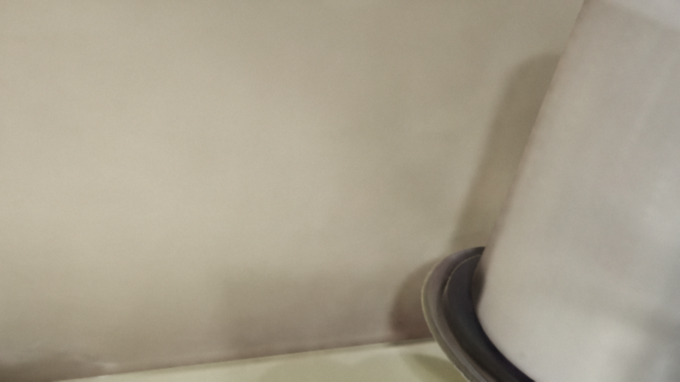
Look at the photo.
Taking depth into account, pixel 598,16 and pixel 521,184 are 7.1 cm apart.
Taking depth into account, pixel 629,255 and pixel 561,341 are 4.3 cm apart.
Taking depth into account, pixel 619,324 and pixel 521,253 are 4.4 cm apart.
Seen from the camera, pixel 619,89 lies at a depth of 22.6 cm.
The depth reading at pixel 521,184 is 27.0 cm.
